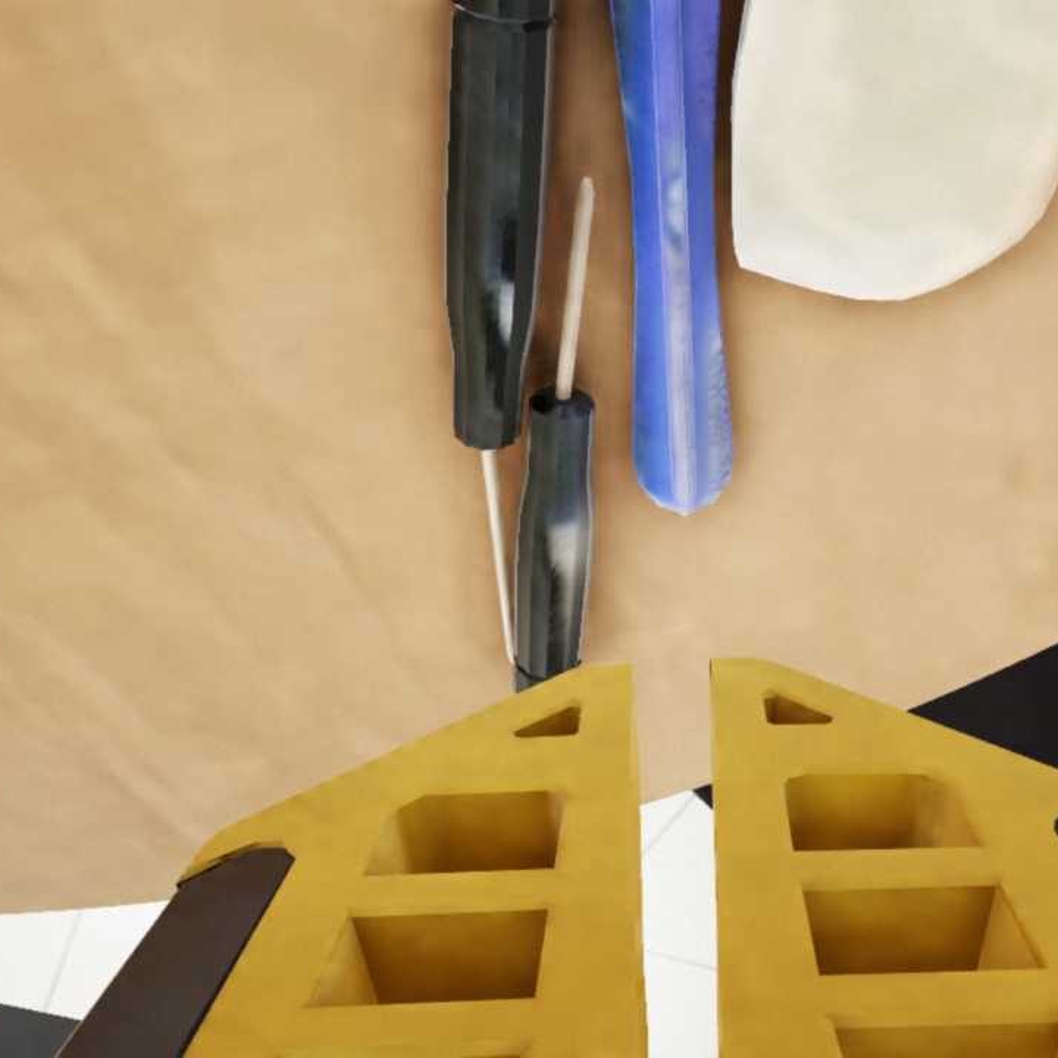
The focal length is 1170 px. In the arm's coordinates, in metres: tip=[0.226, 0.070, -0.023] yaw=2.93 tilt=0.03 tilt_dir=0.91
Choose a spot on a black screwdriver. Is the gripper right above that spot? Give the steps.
Black screwdriver: at (541, 657)
Where the gripper would land: (672, 447)
Error right in the picture: about -0.016 m
Error up in the picture: about -0.029 m
Picture right, in the arm's axes = (cos(yaw), sin(yaw)) = (cos(2.93), sin(2.93)) = (-0.978, 0.210)
Picture up, in the arm's axes = (-sin(yaw), cos(yaw)) = (-0.210, -0.978)
Move = error right * picture right + error up * picture up = -0.016 * (-0.978, 0.210) + (-0.029) * (-0.210, -0.978) = (0.022, 0.025) m
Target = tip + move = (0.226, 0.070) + (0.022, 0.025) = (0.248, 0.095) m
Length of the move = sqrt(0.022^2 + 0.025^2) = 0.033 m
Lined up (within 0.02 m)? 0.033 >= 0.02, so no
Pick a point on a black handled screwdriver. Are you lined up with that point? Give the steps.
Black handled screwdriver: at (507, 77)
Where the gripper would land: (672, 447)
Error right in the picture: about -0.013 m
Error up in the picture: about 0.040 m
Picture right, in the arm's axes = (cos(yaw), sin(yaw)) = (cos(2.93), sin(2.93)) = (-0.978, 0.210)
Picture up, in the arm's axes = (-sin(yaw), cos(yaw)) = (-0.210, -0.978)
Move = error right * picture right + error up * picture up = -0.013 * (-0.978, 0.210) + 0.040 * (-0.210, -0.978) = (0.004, -0.042) m
Target = tip + move = (0.226, 0.070) + (0.004, -0.042) = (0.230, 0.028) m
Length of the move = sqrt(0.004^2 + (-0.042)^2) = 0.042 m
Lined up (within 0.02 m)? 0.042 >= 0.02, so no
